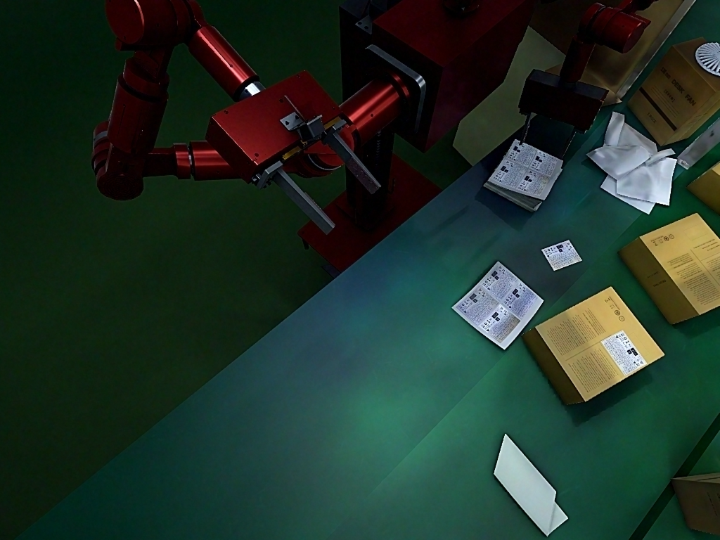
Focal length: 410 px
distance the big brown carton at 674,112 and the white paper sheet at 659,180
[centimeters] No need to be exact. Answer: 19
is the folded white paper at 519,469 over 15 cm wide Answer: no
Quick check: width of the white label sheet at 477,308? [centimeters] No need to be exact. Answer: 8
Tell me the width of the labelled brown box at 602,358 in the real world. [centimeters] No need to be exact. Answer: 23
Can you estimate how far the white label sheet at 477,308 is from the folded white paper at 519,469? [centimeters] No need to be exact. Answer: 35
